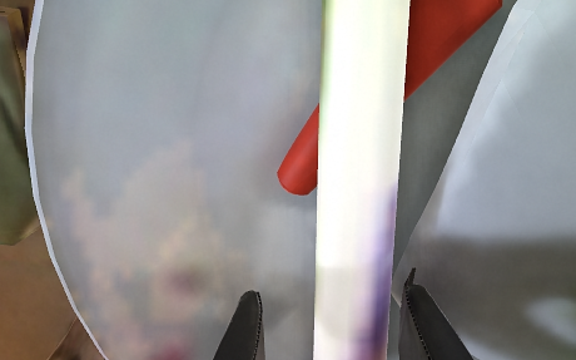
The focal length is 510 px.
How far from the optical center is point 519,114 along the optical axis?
8.4 cm

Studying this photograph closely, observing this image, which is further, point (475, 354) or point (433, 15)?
point (475, 354)

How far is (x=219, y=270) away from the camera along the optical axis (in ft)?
0.388

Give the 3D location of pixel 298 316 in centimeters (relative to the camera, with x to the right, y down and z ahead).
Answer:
(0.3, 3.4, 12.9)

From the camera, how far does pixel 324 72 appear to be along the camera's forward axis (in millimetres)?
85

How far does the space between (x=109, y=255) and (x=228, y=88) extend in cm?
3.9

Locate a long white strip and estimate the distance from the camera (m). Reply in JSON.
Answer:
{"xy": [358, 162], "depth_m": 0.092}

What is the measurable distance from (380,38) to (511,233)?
0.157ft

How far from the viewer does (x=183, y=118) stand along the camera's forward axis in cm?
9.7

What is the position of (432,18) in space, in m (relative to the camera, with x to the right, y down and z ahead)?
(0.025, -0.028, 0.087)

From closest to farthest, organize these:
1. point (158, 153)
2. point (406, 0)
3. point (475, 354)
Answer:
point (406, 0)
point (158, 153)
point (475, 354)

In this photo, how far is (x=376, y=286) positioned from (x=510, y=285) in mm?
28

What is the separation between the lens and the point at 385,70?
0.268ft

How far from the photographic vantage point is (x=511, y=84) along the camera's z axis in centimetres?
8.2

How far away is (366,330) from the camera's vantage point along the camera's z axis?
118 mm

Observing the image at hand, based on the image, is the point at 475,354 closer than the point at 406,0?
No

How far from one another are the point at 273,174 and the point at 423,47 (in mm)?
42

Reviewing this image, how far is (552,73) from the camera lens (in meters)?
0.078
